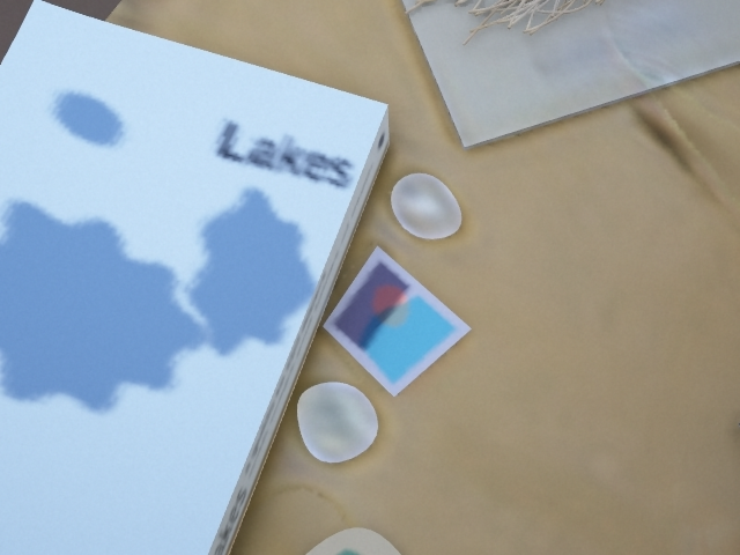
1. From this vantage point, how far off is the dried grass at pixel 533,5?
Approximately 53.3 cm
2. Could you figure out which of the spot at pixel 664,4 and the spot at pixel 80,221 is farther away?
The spot at pixel 664,4
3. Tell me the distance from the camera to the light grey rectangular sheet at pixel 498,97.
Approximately 50.7 cm
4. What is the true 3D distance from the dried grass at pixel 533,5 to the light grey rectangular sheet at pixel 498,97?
Approximately 7.2 cm
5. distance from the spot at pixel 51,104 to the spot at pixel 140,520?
Approximately 23.9 cm
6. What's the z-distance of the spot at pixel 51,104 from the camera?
Approximately 47.7 cm
